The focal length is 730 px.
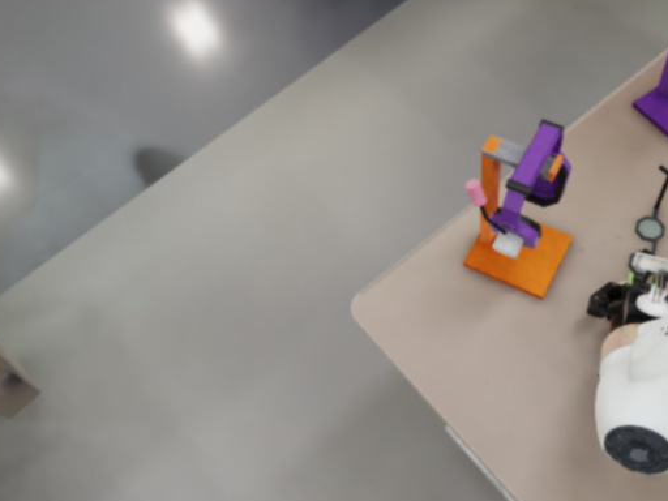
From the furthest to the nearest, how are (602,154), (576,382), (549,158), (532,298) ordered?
(602,154) > (532,298) > (576,382) > (549,158)

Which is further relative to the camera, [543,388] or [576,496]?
[543,388]

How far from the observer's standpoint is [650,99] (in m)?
1.141

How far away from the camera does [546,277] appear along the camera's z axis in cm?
102.5

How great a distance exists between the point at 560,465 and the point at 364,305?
0.345m

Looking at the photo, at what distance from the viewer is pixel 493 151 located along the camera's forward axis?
0.869 metres

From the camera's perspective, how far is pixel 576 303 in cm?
101.1

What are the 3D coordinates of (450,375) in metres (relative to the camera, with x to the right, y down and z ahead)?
(0.161, 0.171, 0.993)

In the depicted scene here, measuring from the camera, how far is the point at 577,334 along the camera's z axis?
98.9 centimetres

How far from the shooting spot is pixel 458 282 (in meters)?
1.057

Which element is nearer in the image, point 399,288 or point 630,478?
point 630,478

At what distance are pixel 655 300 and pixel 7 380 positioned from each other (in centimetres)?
166.9

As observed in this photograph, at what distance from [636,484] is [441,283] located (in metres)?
0.369

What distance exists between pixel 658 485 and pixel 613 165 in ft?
1.587

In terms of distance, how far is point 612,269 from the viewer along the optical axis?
1.027 metres

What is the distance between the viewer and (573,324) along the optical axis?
3.273ft

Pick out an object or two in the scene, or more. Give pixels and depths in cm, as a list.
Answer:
- headset (510, 223): 86.5 cm
- spectacles (651, 227): 104.3 cm

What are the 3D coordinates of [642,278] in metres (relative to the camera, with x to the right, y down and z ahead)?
(0.428, 0.039, 0.985)
